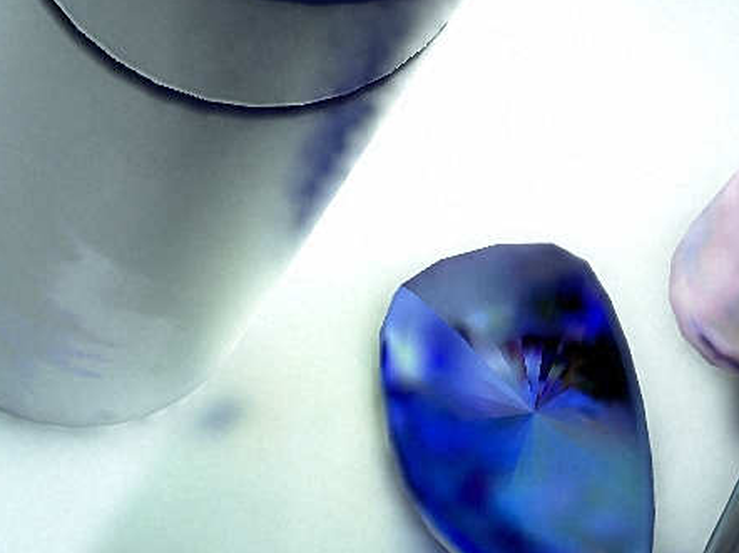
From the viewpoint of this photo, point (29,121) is 61.3 cm away.
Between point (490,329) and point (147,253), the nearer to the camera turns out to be point (147,253).
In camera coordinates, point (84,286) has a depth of 65.9 cm.
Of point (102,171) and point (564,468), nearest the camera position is point (102,171).
